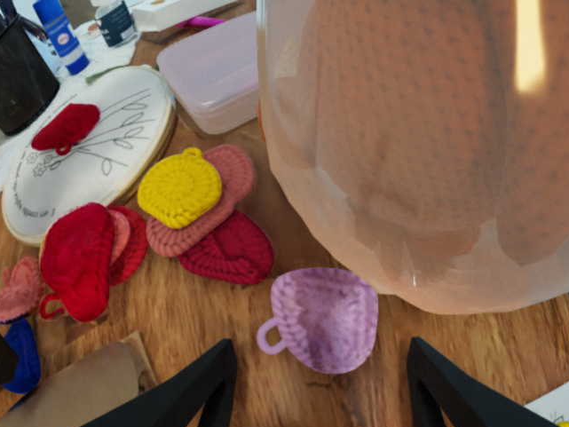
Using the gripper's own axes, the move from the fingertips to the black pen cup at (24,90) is 277 mm to the left, 132 mm up and 144 mm forward.
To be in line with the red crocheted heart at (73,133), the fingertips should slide 171 mm to the left.
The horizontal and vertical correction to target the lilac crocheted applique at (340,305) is 8 mm to the right and 3 mm up.
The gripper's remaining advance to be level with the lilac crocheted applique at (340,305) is 25 mm.
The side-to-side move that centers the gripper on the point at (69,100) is 210 mm to the left.
